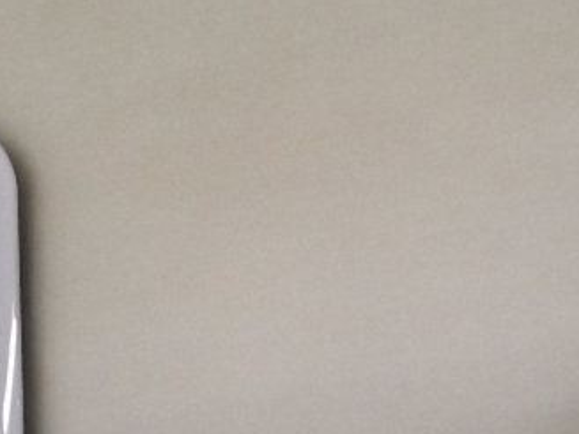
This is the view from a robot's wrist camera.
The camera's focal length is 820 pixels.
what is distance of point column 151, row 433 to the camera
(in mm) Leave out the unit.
262
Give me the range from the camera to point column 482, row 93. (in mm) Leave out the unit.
264
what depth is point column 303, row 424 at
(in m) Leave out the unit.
0.253
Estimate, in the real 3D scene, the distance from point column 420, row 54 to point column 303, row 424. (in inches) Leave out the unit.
4.9
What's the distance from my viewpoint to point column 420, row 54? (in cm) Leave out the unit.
27.1
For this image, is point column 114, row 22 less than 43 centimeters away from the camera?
yes
